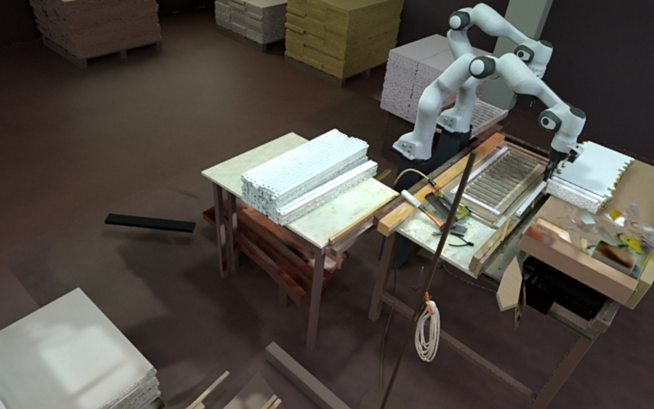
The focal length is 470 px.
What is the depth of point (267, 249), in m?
2.882
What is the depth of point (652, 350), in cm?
278.2
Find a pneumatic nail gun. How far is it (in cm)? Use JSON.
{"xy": [436, 206], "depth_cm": 225.8}
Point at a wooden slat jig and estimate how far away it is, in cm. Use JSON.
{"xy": [522, 163], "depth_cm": 268.7}
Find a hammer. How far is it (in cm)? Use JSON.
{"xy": [428, 213], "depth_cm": 221.0}
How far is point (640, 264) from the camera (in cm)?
184.8
